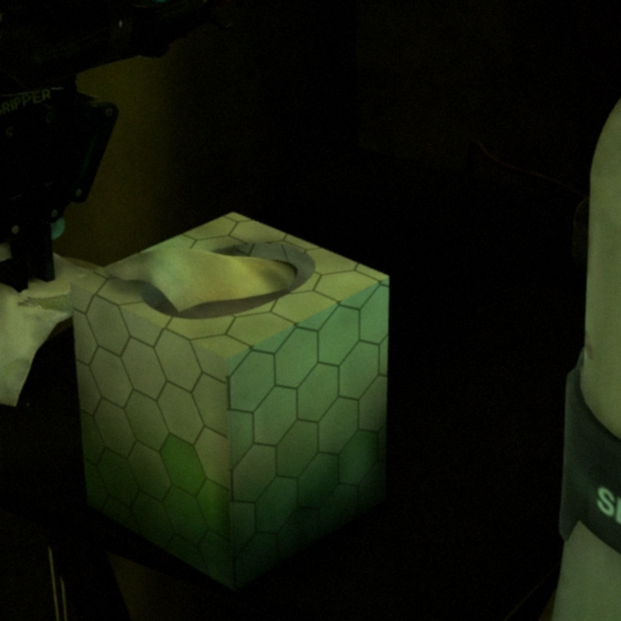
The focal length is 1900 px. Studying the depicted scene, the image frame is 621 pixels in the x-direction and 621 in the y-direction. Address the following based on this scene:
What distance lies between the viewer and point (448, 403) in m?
1.056

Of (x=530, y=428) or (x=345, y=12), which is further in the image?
(x=345, y=12)

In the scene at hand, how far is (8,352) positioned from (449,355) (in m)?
0.256

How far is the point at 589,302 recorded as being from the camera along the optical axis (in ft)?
1.776

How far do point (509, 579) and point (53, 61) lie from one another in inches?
12.85

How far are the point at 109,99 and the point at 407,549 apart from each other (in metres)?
0.506

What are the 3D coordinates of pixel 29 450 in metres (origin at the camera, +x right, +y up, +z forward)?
(-0.151, -0.075, 1.022)

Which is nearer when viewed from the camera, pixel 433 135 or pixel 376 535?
pixel 376 535

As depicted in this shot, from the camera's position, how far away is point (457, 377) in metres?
1.082

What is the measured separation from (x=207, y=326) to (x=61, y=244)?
464 millimetres

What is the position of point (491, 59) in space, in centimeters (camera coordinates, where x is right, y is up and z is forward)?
(17.4, 24.2, 183.4)

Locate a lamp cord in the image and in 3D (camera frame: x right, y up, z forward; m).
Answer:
[574,193], at (0.179, 0.079, 1.289)

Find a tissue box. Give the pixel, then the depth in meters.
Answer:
(264, 441), 0.882 meters

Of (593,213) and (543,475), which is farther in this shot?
(543,475)

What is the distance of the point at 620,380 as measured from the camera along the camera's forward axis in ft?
1.731

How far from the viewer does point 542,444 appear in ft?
3.335

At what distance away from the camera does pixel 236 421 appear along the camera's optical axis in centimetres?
86.3

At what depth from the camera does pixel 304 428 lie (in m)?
0.902

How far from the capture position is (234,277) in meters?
0.902
